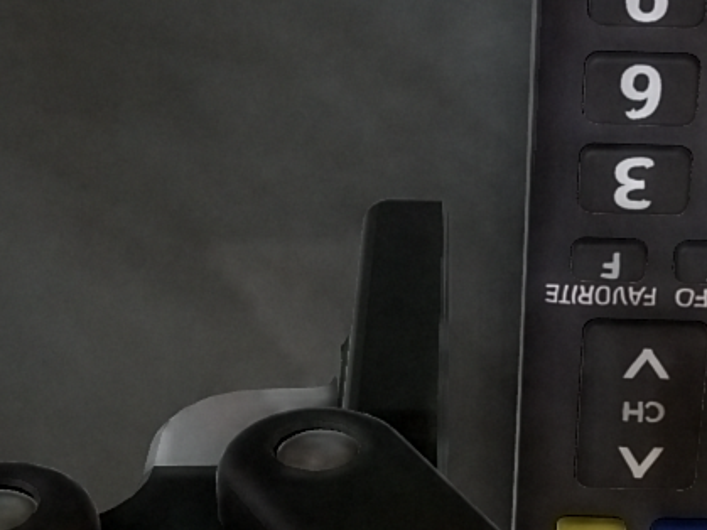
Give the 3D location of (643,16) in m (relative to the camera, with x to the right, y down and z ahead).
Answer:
(0.028, -0.024, 0.195)

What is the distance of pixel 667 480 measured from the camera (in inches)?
8.82

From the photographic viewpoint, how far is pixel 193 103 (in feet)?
0.755

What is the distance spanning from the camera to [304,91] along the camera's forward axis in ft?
0.751

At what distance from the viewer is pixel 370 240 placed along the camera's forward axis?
0.156 metres

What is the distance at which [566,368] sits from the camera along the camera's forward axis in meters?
0.219

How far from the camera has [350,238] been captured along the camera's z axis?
0.238 meters

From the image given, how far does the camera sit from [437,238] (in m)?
0.155

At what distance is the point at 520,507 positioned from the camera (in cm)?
23.0

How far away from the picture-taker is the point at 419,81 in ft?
0.747
